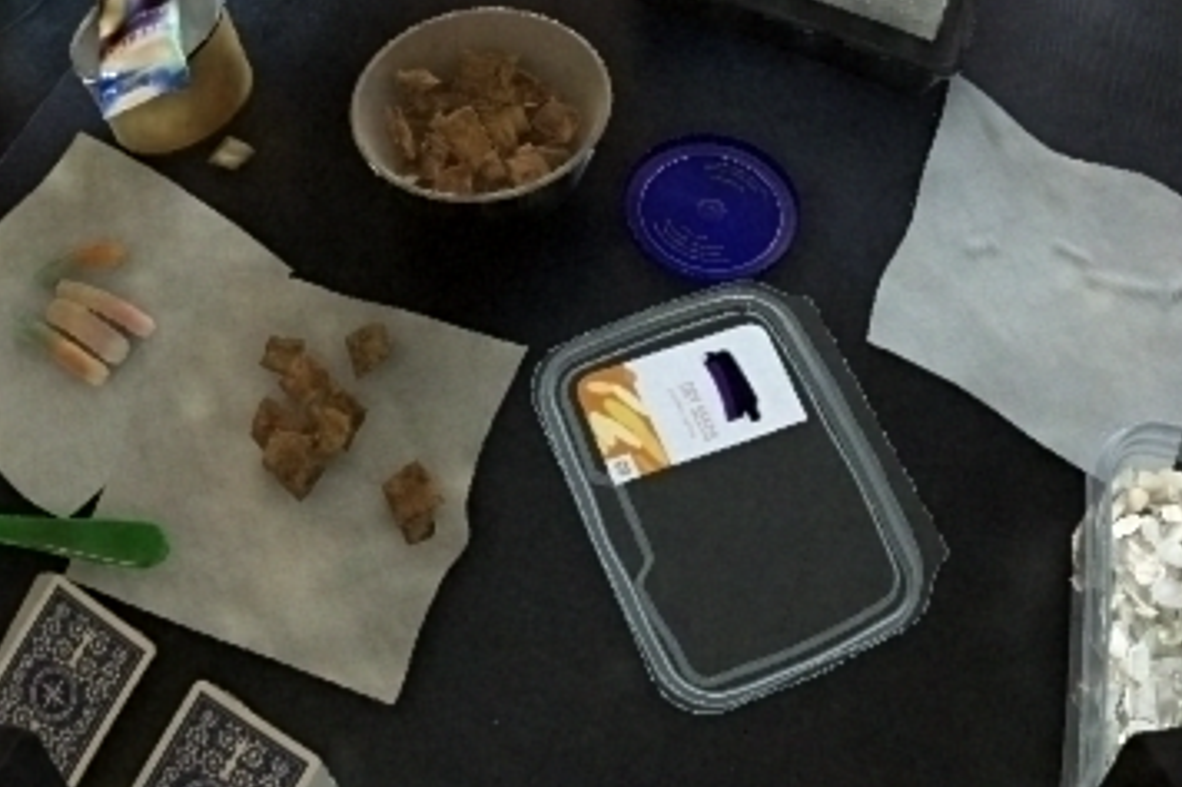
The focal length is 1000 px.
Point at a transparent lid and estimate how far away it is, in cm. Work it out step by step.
Position in the image: (821, 559)
Edges: (664, 304), (824, 670)
Apparent size = sqrt((824 - 664)^2 + (670 - 304)^2) = 399 px
Real size: about 17.4 cm
Distance from the camera = focal length * real size / apparent size = 1000 * 17.4 / 399 = 43.6 cm
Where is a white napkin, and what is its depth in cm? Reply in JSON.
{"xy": [1044, 263], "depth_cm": 45.6}
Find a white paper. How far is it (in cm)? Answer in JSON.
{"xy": [346, 579], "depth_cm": 39.6}
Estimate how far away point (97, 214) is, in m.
0.463
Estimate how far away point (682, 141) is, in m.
0.473
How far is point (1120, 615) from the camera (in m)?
0.359
